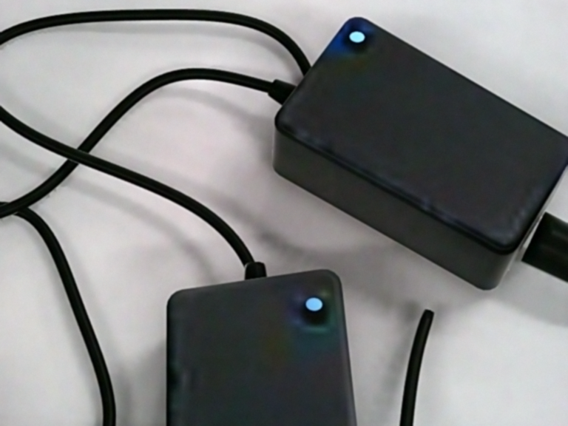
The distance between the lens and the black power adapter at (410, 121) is thirty-six centimetres.
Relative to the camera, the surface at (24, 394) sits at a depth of thirty-five centimetres.
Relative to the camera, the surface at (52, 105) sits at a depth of thirty-nine centimetres.
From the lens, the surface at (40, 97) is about thirty-nine centimetres away.
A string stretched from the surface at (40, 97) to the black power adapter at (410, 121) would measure twelve centimetres.
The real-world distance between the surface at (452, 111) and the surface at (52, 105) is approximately thirteen centimetres.
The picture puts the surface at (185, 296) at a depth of thirty-three centimetres.
